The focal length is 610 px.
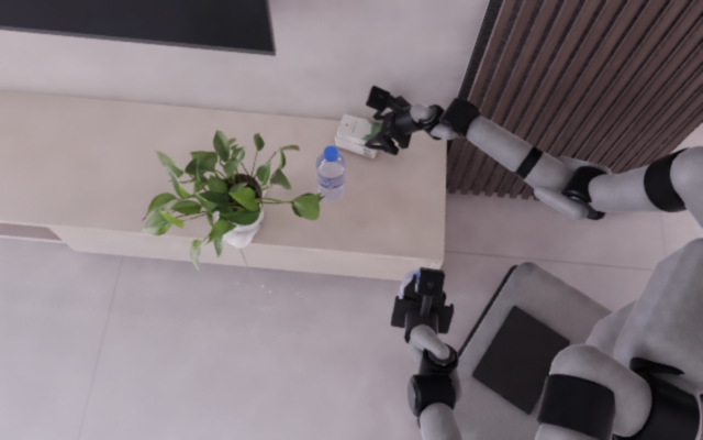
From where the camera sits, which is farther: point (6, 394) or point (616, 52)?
point (6, 394)

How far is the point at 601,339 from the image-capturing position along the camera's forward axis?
42.19 inches

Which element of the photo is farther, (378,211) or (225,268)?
(225,268)

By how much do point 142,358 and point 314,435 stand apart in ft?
1.575

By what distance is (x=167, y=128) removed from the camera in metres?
1.484

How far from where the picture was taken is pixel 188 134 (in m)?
1.478

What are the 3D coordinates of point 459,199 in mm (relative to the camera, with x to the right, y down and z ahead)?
(311, -58, 1749)

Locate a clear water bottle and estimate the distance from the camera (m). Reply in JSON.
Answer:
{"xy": [328, 184], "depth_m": 1.314}

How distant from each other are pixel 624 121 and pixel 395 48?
0.550 m

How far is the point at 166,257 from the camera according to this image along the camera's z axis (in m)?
1.551

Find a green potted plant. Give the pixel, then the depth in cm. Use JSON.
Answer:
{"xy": [243, 195], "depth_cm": 115.1}

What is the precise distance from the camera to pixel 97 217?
1388mm

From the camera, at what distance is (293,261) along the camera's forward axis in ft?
4.884

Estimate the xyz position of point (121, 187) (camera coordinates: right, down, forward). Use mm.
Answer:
(-537, -76, 1418)

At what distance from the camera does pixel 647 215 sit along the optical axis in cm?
174.8

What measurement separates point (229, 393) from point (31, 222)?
24.24 inches

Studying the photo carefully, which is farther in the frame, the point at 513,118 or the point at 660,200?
the point at 513,118

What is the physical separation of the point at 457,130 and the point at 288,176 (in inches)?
17.66

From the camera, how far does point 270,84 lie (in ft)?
4.563
